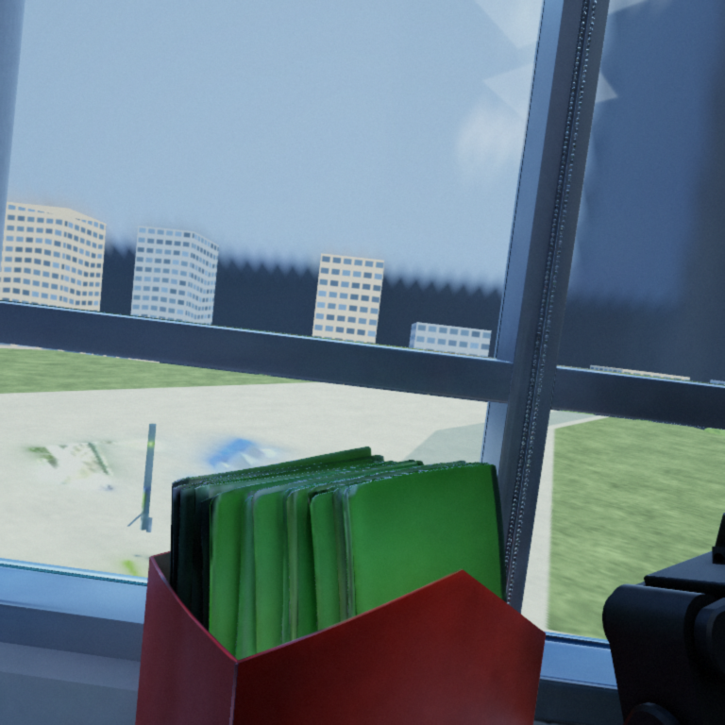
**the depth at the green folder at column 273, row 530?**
Around 38.9 cm

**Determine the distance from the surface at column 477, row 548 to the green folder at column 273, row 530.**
Around 26.3 cm

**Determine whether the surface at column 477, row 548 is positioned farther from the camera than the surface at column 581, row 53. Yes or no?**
No

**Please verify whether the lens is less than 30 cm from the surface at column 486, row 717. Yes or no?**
No

